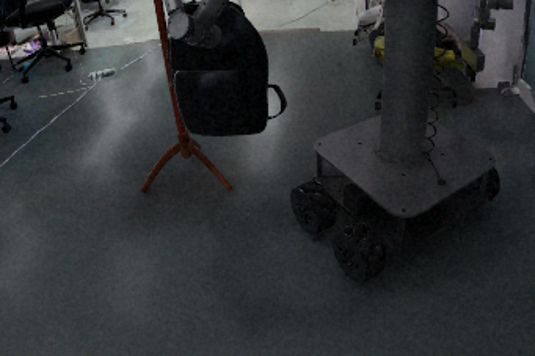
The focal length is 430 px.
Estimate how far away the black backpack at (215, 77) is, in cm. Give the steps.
Real size ≈ 31.4 cm
Edges: (175, 93), (268, 57)
Size in pixels = √((268 − 175)² + (93 − 57)²) = 100 px
Distance = focal length × real size / size in pixels = 430 × 31.4 / 100 = 135.0 cm
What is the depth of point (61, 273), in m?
1.395
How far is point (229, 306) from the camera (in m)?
1.249
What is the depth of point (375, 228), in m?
1.280
